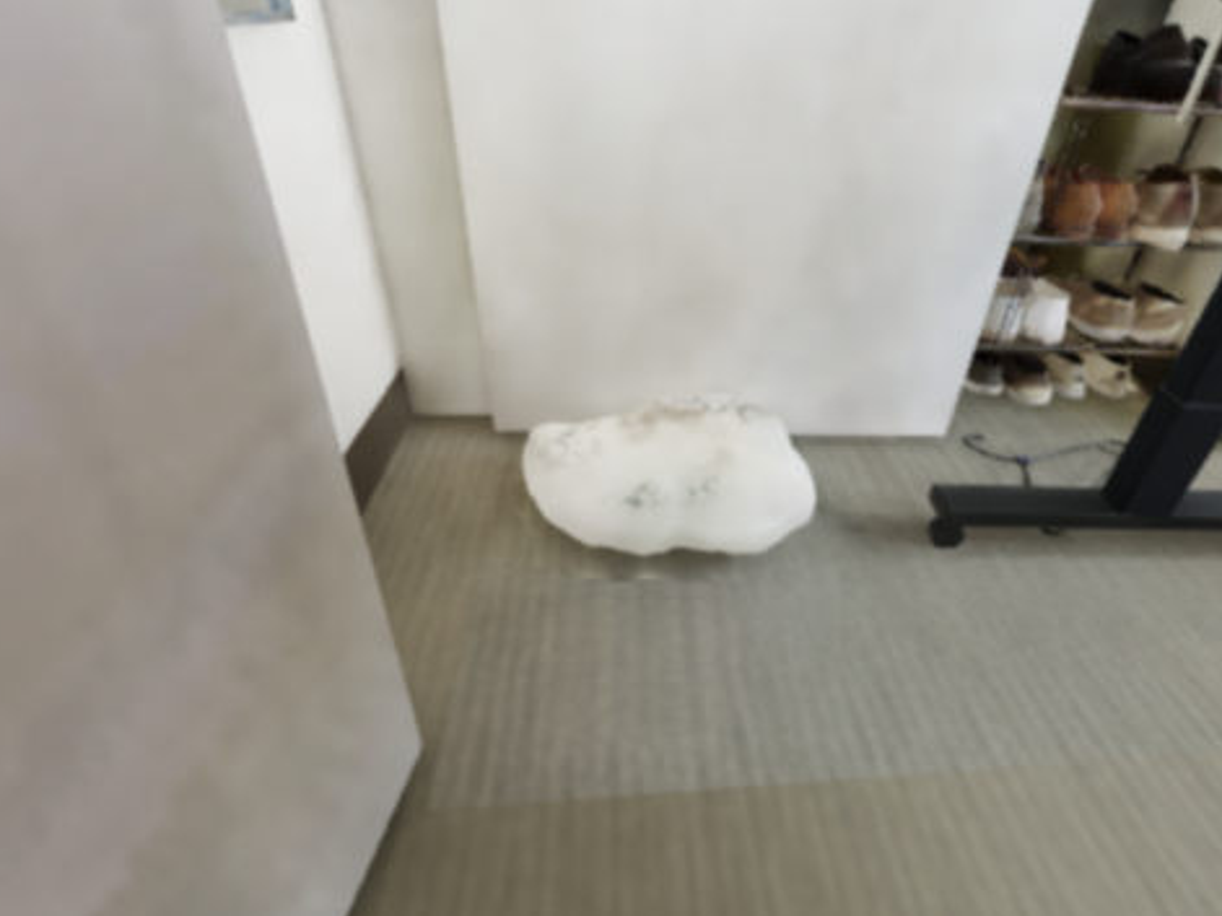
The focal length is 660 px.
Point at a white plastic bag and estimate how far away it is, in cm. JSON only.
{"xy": [740, 504], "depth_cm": 85.1}
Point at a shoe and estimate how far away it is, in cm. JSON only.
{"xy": [1166, 208], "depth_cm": 111.8}
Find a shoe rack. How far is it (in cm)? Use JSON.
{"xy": [1129, 105], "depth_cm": 103.1}
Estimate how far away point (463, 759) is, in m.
0.635
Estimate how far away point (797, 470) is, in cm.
97.5
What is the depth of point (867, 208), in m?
0.939
